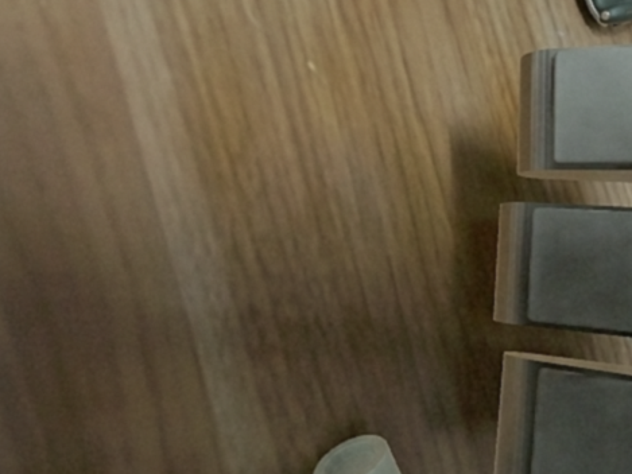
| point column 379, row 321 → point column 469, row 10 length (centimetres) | 10.1 |
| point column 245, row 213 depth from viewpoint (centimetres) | 14.8 |
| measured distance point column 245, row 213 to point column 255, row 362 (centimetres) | 3.5 |
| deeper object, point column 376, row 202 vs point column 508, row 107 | point column 508, row 107 |
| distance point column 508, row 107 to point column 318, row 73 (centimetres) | 6.9 |
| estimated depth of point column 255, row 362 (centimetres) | 14.7 |
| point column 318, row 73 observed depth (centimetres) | 16.0 |
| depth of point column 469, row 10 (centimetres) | 18.7 |
